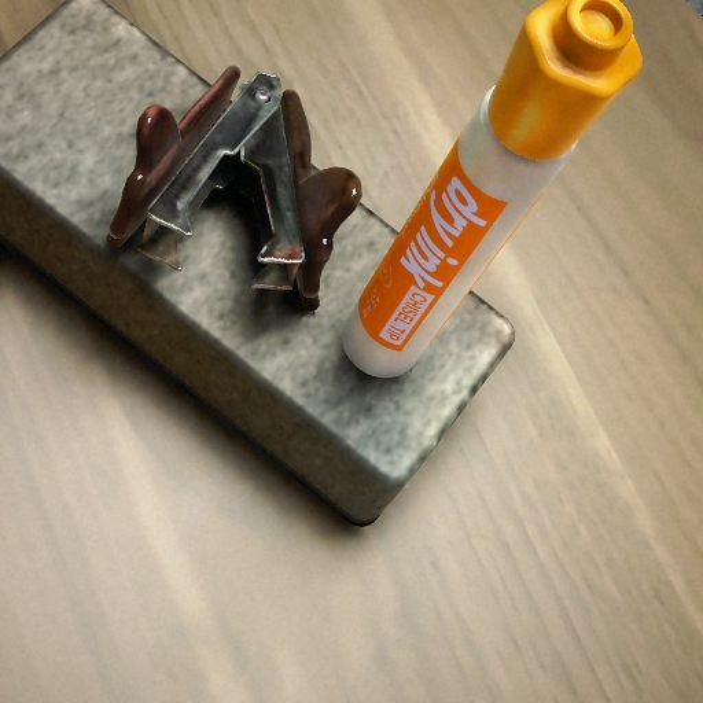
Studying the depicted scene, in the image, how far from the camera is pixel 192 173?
1.070 ft

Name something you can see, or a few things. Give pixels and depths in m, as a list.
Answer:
- orange marker (437,250): 0.293 m

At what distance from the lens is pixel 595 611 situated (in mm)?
364

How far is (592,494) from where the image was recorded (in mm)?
376

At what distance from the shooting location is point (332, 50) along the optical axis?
0.41m

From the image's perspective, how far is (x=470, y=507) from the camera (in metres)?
0.37

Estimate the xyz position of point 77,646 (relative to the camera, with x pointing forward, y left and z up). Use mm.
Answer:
(330, 56, -60)

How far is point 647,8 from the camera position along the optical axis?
441mm

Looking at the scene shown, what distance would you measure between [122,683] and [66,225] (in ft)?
0.31

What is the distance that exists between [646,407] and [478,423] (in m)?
0.04

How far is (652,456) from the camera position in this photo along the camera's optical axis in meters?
0.38

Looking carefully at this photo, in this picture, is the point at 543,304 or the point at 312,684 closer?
the point at 312,684

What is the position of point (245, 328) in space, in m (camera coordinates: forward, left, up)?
(0.338, 0.022, 0.005)

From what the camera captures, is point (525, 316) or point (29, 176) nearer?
point (29, 176)

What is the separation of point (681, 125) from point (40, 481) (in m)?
0.20

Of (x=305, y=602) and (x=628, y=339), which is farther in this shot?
(x=628, y=339)

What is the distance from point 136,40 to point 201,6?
4.7cm

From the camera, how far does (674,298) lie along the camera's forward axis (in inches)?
15.92
